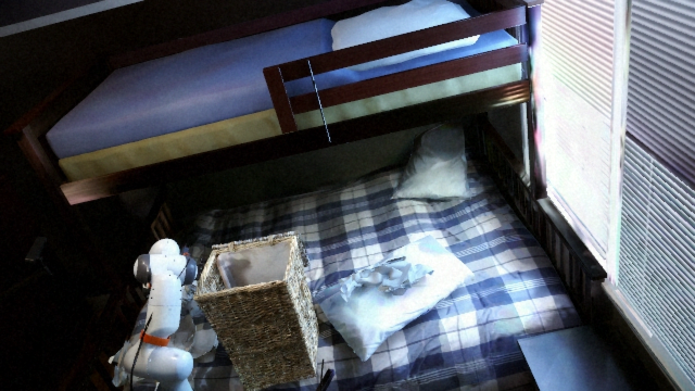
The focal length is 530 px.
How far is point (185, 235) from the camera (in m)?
3.234
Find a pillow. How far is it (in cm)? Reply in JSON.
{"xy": [445, 166], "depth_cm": 307.1}
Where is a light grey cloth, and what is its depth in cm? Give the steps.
Location: (402, 272)
Edges: (341, 288), (433, 269)
Size in the image = √((433 − 341)² + (288 − 269)²) = 94 px
Actual size ≈ 40.5 cm
Distance = focal length × actual size ÷ size in the image = 530 × 40.5 ÷ 94 = 228.4 cm
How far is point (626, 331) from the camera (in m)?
2.028
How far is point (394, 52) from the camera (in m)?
2.128
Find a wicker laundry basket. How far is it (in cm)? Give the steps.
Location: (263, 336)
Edges: (244, 240), (270, 386)
Size in the image = √((270 − 244)² + (386 − 240)²) = 148 px
Actual size ≈ 60.9 cm
Distance = focal length × actual size ÷ size in the image = 530 × 60.9 ÷ 148 = 218.1 cm
